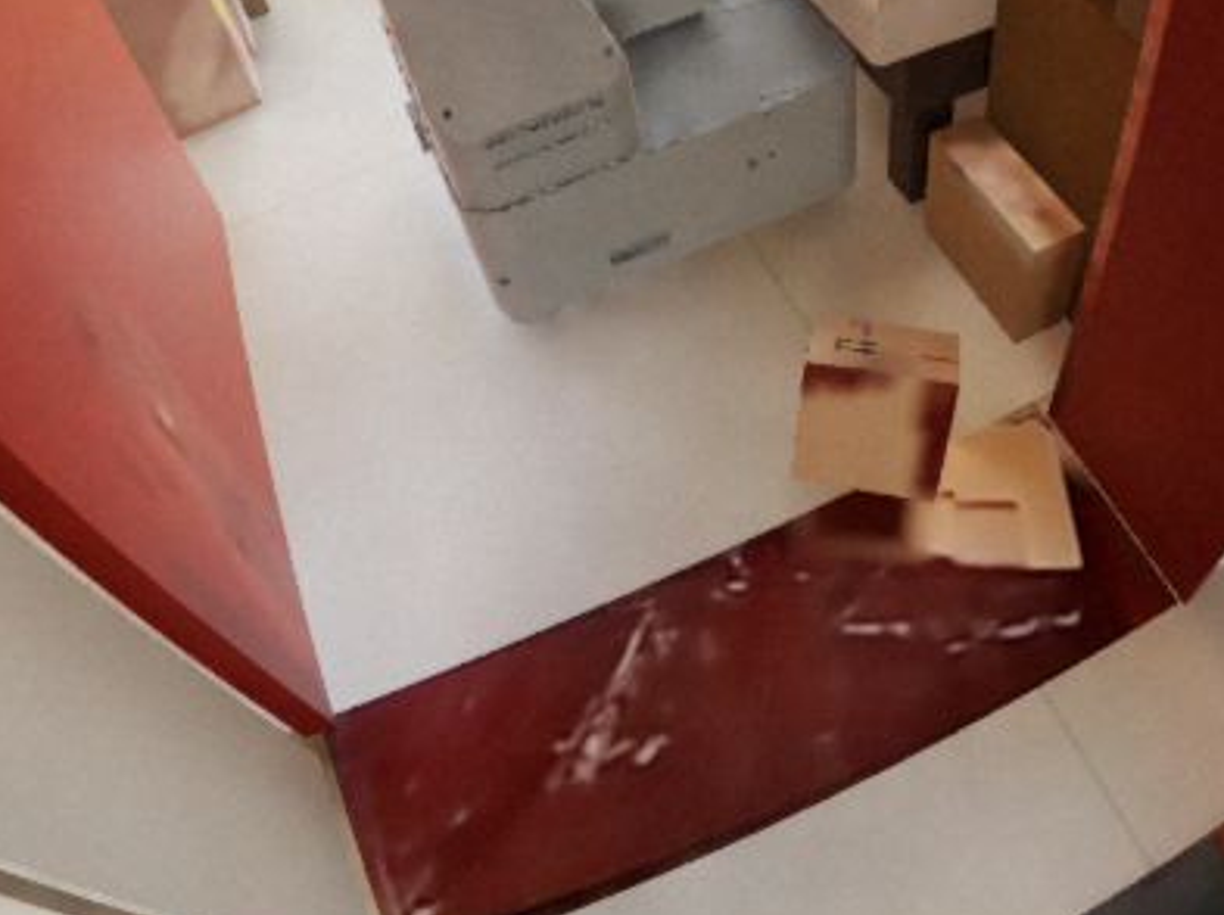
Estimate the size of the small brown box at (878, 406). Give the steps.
Real size ~ 15.2 cm
Endpoints: (800, 394), (952, 419)
Size in the image = sqrt((952 - 800)**2 + (419 - 394)**2) = 154 px
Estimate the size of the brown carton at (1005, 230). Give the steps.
Real size ~ 25.5 cm
Endpoints: (931, 135), (1064, 305)
Size in the image = sqrt((1064 - 931)**2 + (305 - 135)**2) = 216 px
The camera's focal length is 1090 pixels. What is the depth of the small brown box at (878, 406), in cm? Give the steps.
Depth = focal length * real size / size in the image = 1090 * 15.2 / 154 = 107.6 cm
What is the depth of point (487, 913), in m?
0.922
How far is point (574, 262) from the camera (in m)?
1.257
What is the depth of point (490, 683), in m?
1.072
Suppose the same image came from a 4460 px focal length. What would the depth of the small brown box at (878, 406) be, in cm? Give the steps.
Depth = focal length * real size / size in the image = 4460 * 15.2 / 154 = 440.2 cm
